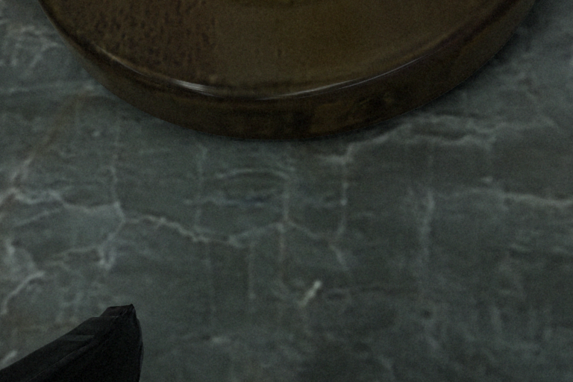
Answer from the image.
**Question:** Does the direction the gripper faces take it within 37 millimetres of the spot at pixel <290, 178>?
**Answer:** no

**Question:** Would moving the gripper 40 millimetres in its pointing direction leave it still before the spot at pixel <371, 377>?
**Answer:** no

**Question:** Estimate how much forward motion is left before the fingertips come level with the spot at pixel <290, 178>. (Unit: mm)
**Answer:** 70 millimetres

